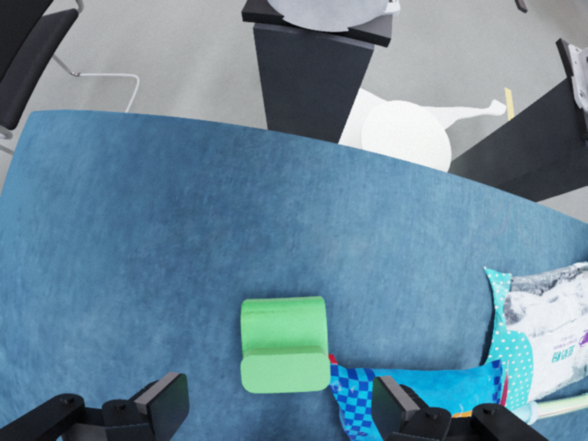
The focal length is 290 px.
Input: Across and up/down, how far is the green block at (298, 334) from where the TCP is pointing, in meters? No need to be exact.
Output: right by 0.01 metres, up by 0.01 metres
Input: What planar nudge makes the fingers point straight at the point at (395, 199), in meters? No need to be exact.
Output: right by 0.10 metres, up by 0.12 metres
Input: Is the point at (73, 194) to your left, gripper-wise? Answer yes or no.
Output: yes
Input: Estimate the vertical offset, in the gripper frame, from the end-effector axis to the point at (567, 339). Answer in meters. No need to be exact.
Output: down by 0.04 metres
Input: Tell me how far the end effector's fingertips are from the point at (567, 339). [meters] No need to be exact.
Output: about 0.31 metres
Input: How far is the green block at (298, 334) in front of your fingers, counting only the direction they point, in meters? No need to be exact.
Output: about 0.08 metres
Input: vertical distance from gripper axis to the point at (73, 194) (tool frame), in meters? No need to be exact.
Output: up by 0.12 metres
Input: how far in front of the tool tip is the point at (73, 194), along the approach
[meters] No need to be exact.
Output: about 0.12 metres
